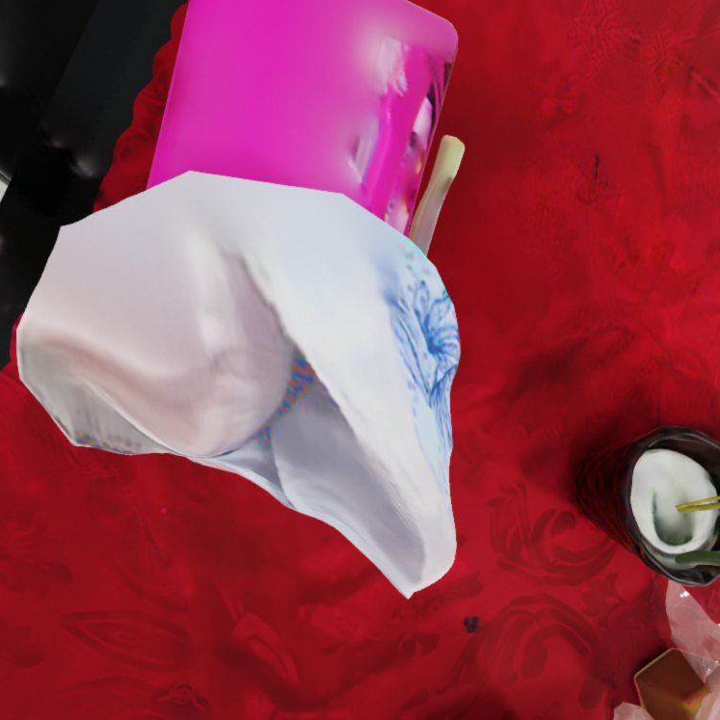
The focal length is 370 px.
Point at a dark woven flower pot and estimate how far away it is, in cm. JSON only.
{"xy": [692, 484], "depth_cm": 30.4}
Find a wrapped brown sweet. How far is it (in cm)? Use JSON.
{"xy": [706, 697], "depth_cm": 29.5}
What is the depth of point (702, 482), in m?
0.307
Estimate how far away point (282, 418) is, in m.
0.168
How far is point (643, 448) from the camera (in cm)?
28.5
